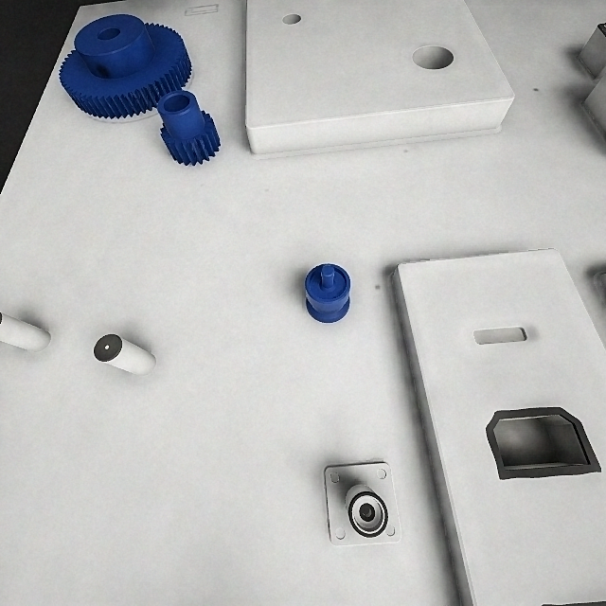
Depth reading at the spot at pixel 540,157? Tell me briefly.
Roughly 128 mm from the viewpoint.
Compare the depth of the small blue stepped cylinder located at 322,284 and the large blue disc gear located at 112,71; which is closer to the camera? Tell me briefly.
The small blue stepped cylinder is nearer the lens.
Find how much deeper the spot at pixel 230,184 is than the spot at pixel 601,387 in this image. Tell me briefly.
by 50 mm
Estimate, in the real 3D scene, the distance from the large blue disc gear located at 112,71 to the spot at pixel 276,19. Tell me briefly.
That's roughly 83 mm.
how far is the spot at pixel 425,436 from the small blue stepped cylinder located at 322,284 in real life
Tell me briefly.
Straight line: 51 mm.
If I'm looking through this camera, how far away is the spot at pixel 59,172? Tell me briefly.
144 mm, roughly.
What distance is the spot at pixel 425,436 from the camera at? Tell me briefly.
88 mm.
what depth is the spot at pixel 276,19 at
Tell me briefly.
Maybe 158 mm.
